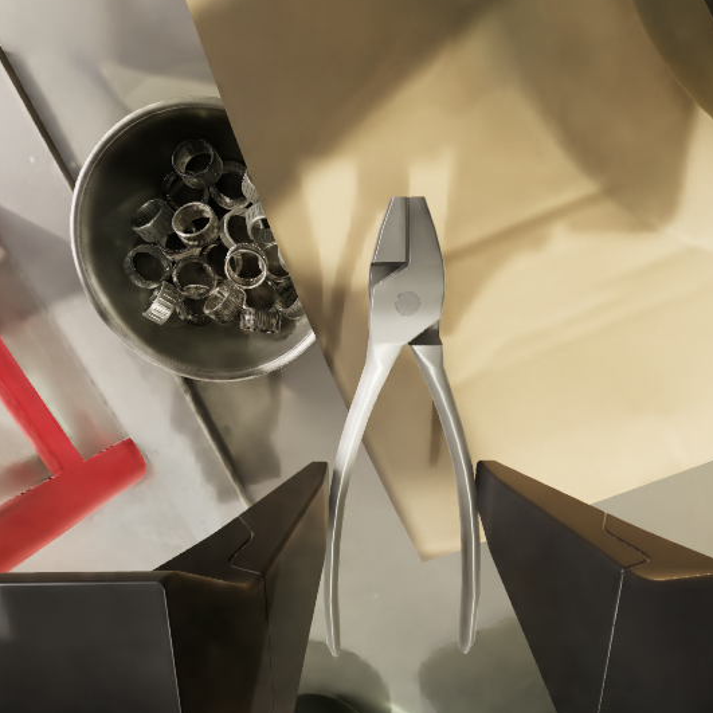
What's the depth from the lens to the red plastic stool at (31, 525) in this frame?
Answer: Around 31.9 cm
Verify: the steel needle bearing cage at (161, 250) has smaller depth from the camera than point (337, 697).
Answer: Yes
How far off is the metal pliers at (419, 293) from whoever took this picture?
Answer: Around 9.0 cm
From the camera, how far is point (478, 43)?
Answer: Around 12.2 cm
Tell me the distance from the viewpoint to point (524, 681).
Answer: Around 51.8 cm
